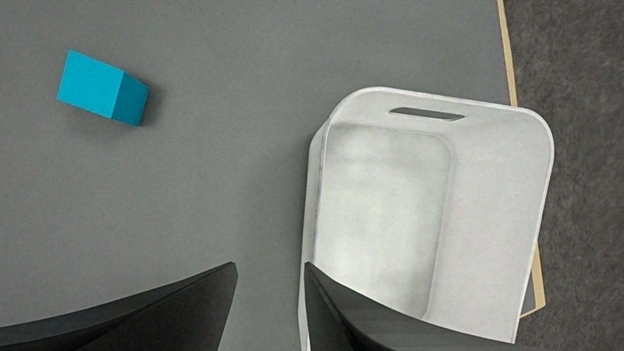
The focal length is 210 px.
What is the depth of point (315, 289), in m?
0.063
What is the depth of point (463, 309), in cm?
24.8
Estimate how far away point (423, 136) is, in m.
0.254
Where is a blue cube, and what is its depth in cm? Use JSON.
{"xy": [83, 71], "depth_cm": 16.5}
